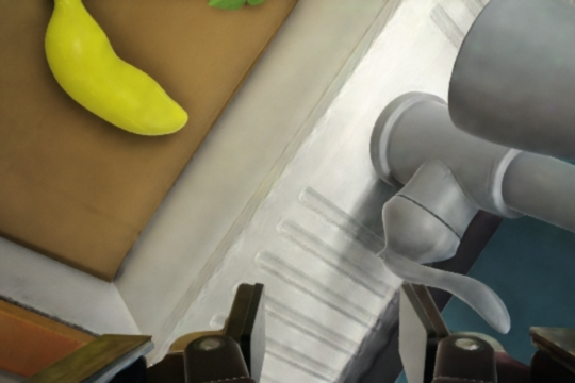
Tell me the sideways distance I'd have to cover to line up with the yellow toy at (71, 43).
left: 113 millimetres
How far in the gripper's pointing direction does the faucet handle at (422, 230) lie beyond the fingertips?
80 millimetres
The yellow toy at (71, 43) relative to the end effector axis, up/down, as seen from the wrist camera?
up: 79 millimetres
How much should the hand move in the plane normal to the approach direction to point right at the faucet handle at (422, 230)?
right: 41 millimetres, up: 2 millimetres
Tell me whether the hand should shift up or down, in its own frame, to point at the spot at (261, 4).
up
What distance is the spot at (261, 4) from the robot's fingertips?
231 millimetres
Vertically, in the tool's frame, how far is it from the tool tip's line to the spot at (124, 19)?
up: 92 millimetres
